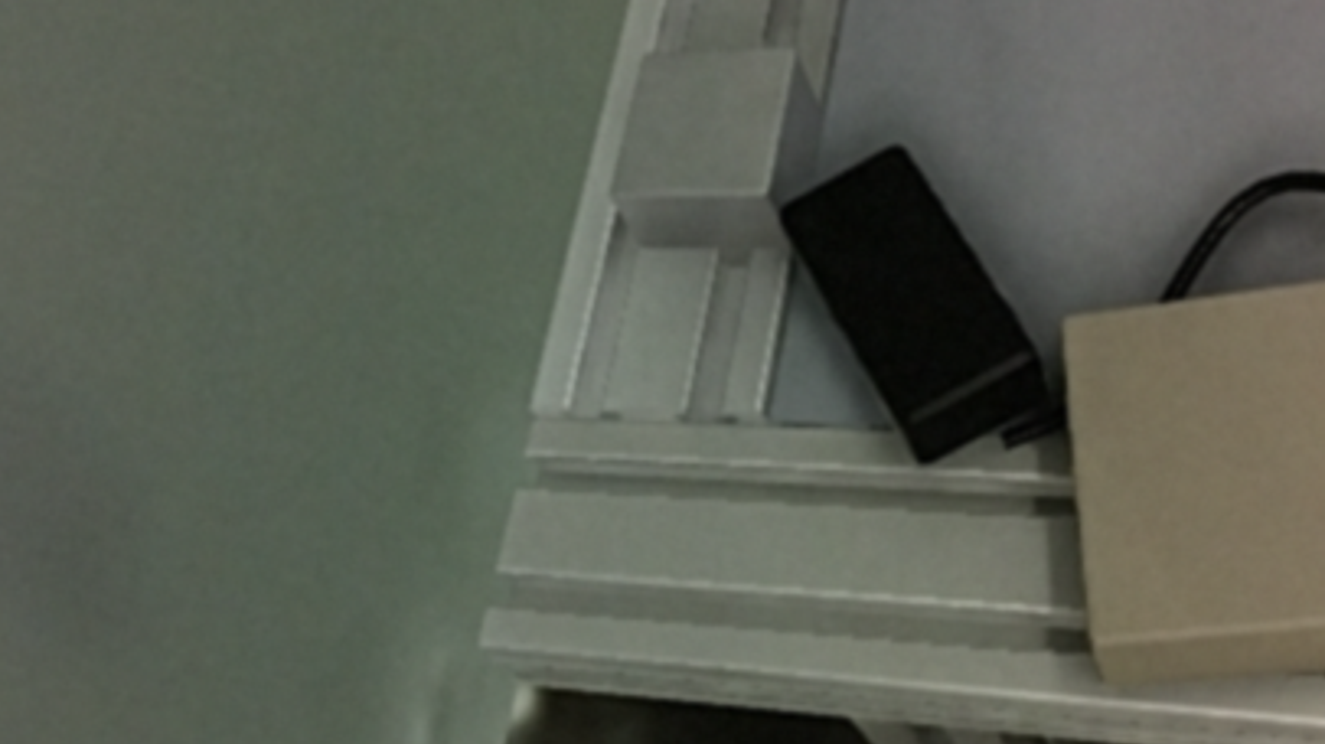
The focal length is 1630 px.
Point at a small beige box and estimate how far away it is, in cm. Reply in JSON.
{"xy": [1293, 546], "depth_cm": 30.0}
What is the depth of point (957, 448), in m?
0.356
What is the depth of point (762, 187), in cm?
37.1
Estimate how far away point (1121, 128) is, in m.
0.382
